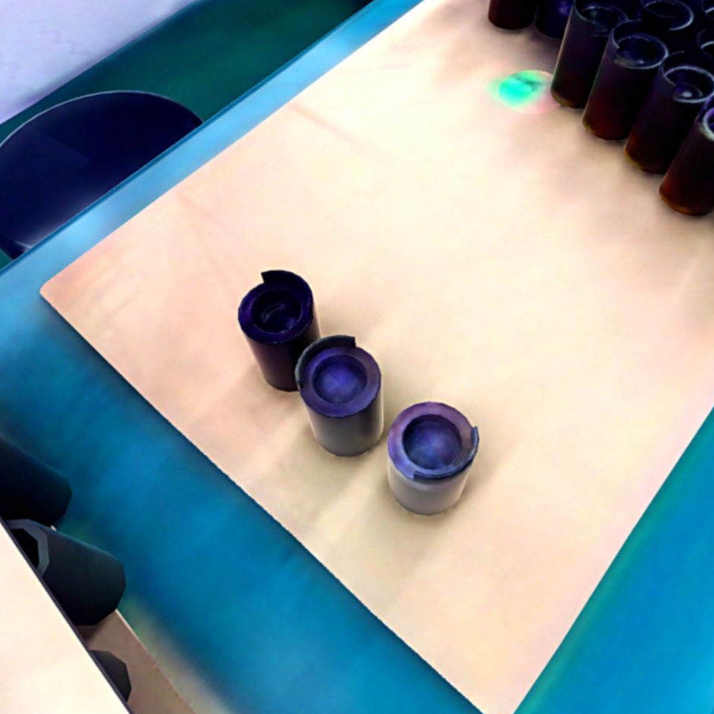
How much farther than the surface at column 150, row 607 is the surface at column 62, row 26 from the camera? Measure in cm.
The surface at column 62, row 26 sits 147.0 cm further back.

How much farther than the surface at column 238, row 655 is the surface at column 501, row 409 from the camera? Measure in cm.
The surface at column 501, row 409 sits 3.7 cm further back.

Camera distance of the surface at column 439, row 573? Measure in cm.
I'd say 21.5 cm.

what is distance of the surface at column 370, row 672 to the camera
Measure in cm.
Close to 20.3 cm.

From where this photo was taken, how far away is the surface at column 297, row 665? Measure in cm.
20.5 cm, roughly.

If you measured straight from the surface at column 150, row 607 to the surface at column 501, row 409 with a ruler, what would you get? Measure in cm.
My estimate is 16.1 cm.

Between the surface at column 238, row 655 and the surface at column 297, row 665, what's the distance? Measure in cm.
2.2 cm or so.

